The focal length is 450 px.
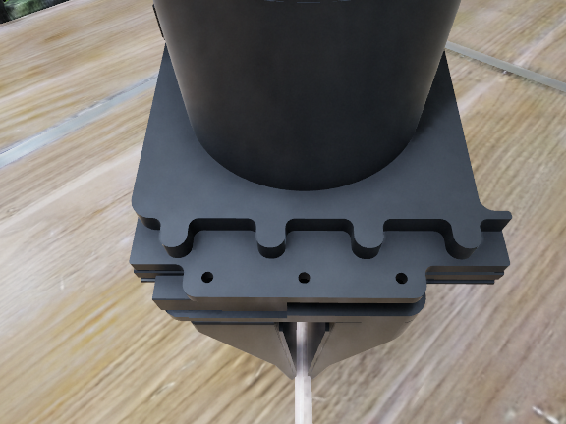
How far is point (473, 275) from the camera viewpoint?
0.316 ft

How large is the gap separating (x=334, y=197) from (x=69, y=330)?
242 mm

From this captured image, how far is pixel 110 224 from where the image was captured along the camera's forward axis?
0.33 m

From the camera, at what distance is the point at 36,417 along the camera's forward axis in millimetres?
242

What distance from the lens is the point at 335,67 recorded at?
0.07 meters

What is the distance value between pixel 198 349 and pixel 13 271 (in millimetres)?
146

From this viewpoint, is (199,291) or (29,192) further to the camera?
(29,192)

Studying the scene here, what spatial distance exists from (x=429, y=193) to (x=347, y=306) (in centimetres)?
3.1

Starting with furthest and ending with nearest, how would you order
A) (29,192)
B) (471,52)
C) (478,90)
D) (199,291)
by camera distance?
1. (471,52)
2. (478,90)
3. (29,192)
4. (199,291)

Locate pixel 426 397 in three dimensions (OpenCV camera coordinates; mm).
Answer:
(78, 101, 242)

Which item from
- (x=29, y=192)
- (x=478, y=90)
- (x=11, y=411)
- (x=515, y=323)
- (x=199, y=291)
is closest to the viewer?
(x=199, y=291)

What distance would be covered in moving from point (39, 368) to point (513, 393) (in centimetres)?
26.6

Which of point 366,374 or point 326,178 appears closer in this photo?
point 326,178

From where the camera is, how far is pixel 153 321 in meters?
0.28

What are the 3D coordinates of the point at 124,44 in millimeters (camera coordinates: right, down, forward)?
(-183, -194, 522)

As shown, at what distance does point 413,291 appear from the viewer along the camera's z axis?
91 mm

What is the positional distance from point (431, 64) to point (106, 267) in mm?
279

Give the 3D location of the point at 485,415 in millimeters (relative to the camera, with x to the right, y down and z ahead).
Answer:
(107, 108, 235)

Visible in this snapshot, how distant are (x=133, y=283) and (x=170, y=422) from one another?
0.317 feet

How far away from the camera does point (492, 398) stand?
241 millimetres

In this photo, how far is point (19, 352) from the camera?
0.878 ft

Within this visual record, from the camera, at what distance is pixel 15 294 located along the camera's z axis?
0.29m

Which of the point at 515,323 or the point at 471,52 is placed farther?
the point at 471,52
